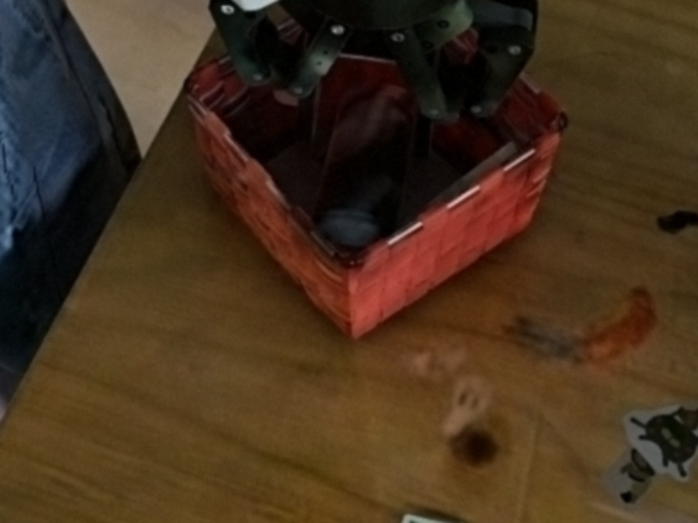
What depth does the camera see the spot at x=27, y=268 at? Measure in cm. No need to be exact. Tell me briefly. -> Around 94 cm.
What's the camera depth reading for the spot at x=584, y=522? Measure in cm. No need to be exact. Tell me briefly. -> About 85 cm.
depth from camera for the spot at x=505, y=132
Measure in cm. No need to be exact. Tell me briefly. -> I'd estimate 91 cm.
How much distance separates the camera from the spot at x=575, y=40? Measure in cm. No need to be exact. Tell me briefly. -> Approximately 100 cm.
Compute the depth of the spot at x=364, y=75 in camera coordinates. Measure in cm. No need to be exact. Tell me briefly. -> Close to 96 cm.
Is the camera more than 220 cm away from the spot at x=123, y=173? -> nope
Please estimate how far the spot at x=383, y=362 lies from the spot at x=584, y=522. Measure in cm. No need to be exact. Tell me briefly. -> About 12 cm apart.
